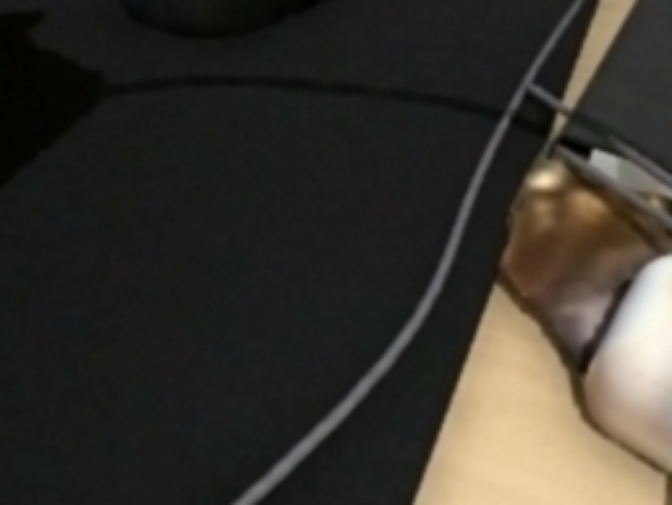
For the log: distance between the surface at (56,422) and the surface at (40,399)? (Unit: centimeters) -> I get 0.6 centimeters.
Could you estimate how far the surface at (40,399) is from the camera? (Unit: centimeters) -> Looks like 9.9 centimeters.
i need the depth for the surface at (231,357)
(Unit: centimeters) -> That's 9.8 centimeters.
how far away is the surface at (283,221) from the surface at (529,150)
(Unit: centimeters) -> About 5.9 centimeters.
Which of the two, the surface at (283,221) or the surface at (189,108), is further from the camera? -> Looks like the surface at (189,108).
Estimate, in the real 3D scene, the distance from the surface at (231,357) to the surface at (189,108). (Unit: centimeters) -> Approximately 7.1 centimeters.
Need depth of the surface at (443,113) from the camera. (Unit: centimeters) -> 13.4 centimeters.
Depth-wise, the surface at (529,150) or the surface at (56,422): which comes first? -> The nearer one is the surface at (56,422).
